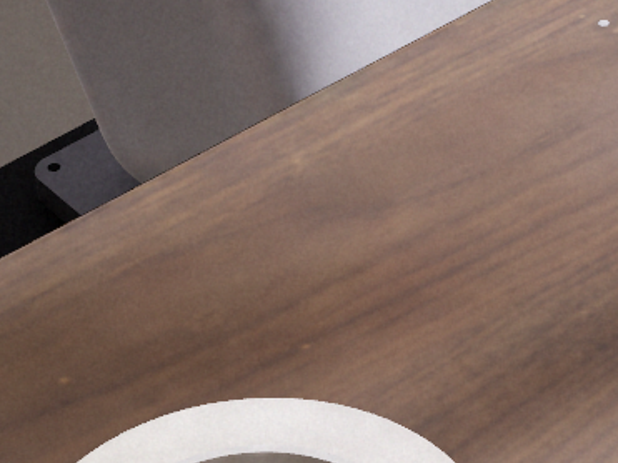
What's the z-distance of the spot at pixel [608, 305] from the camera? 114.0 cm
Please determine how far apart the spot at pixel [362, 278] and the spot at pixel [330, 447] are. 12.8 cm
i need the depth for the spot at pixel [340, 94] 121.7 cm
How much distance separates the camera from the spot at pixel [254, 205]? 118.2 cm
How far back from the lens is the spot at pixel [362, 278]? 115.5 cm
